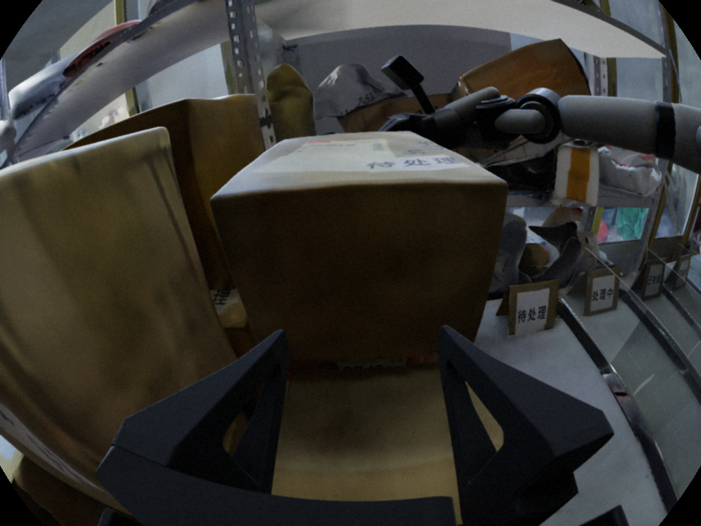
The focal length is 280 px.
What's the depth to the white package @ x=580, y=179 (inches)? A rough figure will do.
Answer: 15 inches.
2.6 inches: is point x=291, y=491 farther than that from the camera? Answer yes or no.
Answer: yes
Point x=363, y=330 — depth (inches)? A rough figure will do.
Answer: About 6 inches.
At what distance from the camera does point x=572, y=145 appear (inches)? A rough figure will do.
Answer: Estimated at 18 inches.
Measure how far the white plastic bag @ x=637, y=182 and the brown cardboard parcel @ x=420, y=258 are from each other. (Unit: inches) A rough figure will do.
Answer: About 29 inches apart.
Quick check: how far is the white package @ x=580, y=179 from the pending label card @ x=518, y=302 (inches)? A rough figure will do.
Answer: Approximately 11 inches.
